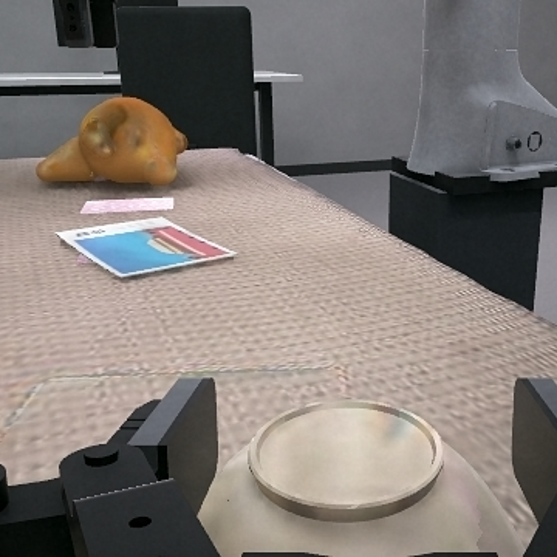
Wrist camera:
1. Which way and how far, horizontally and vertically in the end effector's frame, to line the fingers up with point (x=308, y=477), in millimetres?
left 13 millimetres / down 17 millimetres
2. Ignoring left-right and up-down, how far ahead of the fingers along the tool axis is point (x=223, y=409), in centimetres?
about 15.6 centimetres
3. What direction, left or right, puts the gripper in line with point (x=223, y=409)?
left
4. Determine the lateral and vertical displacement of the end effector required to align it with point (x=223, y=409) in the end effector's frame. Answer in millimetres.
left 62 millimetres / down 58 millimetres
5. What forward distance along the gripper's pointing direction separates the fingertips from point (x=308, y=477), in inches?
about 0.4 inches
